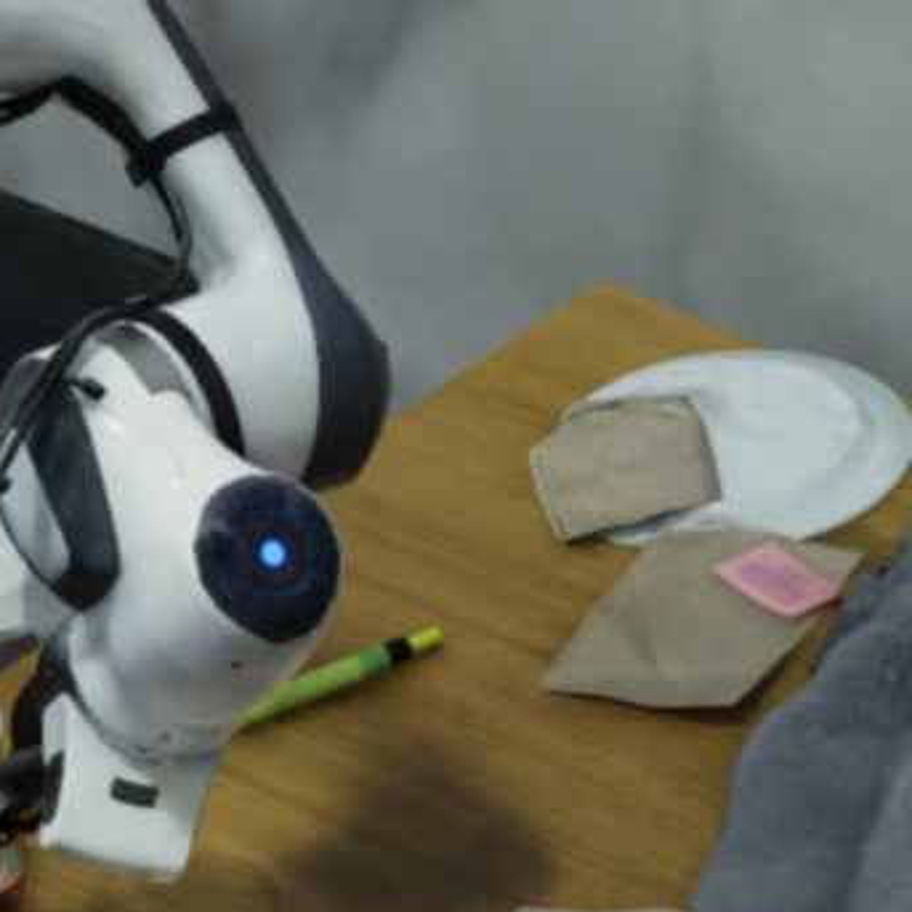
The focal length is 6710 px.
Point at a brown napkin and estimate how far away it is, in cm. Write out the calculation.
Pixel: (575, 469)
Opposite edges: (535, 480), (709, 438)
Size in pixels = sqrt((709 - 535)^2 + (480 - 438)^2) = 179 px
Physical size: about 9.1 cm
Distance from the camera = focal length * physical size / size in pixels = 6710 * 9.1 / 179 = 341.1 cm
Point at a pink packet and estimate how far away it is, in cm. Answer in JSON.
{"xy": [798, 583], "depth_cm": 331.4}
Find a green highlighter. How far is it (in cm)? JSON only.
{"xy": [344, 668], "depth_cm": 329.8}
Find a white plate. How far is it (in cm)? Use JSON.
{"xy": [814, 466], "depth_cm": 338.6}
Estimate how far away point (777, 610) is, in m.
3.297
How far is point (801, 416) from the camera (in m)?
3.427
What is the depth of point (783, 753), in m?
3.152
